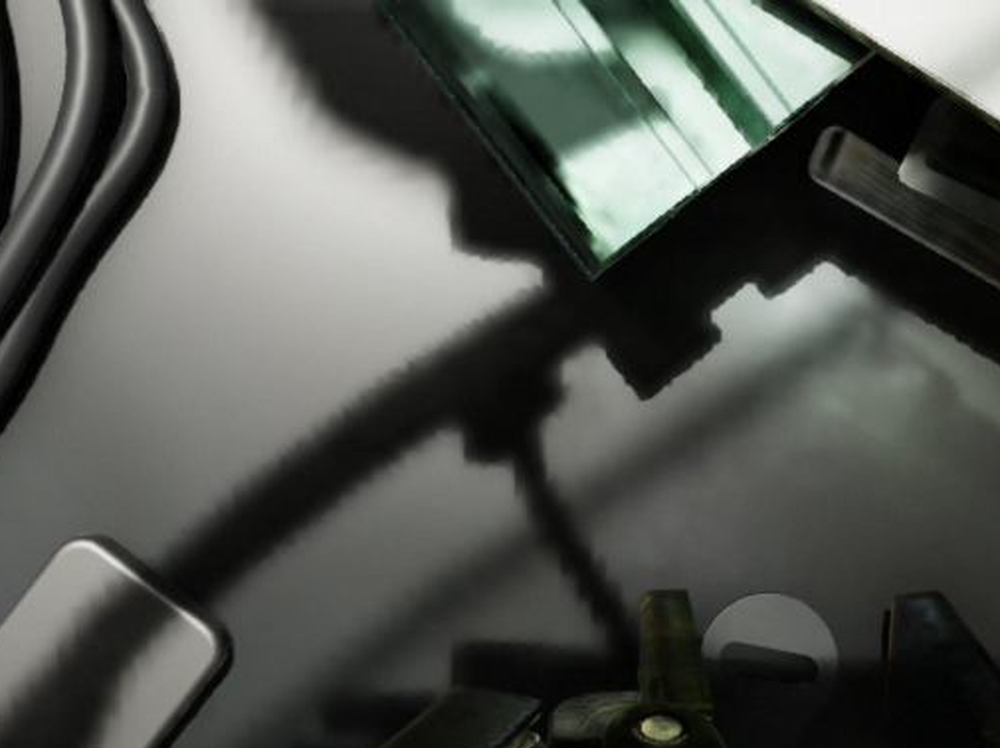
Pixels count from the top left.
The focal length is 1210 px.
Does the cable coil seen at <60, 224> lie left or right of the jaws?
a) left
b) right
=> a
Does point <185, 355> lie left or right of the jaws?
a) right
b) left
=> b
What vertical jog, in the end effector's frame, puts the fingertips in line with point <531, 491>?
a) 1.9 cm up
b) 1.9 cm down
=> a
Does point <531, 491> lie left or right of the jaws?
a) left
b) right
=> a
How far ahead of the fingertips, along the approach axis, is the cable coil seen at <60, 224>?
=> 1.6 cm
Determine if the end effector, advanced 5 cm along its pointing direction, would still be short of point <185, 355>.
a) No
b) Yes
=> a
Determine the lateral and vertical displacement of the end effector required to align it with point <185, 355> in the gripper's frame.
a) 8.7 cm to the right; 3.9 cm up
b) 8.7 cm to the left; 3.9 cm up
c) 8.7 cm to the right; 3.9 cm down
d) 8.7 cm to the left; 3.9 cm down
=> b
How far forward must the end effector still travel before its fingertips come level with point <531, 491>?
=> 1.5 cm
